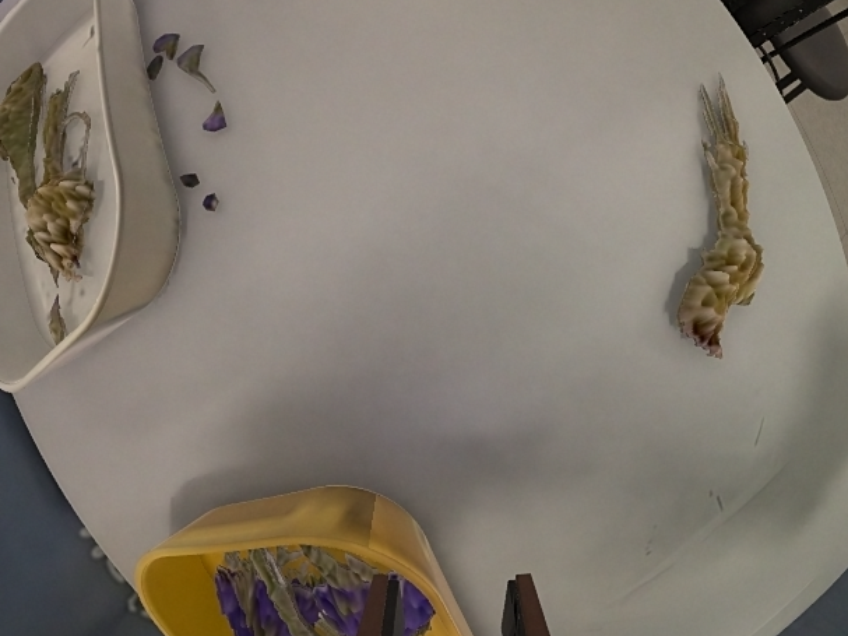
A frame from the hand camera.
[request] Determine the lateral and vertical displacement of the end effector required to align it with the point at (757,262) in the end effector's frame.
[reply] It's 147mm to the right and 93mm up in the gripper's frame.
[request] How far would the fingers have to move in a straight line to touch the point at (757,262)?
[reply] Close to 192mm.
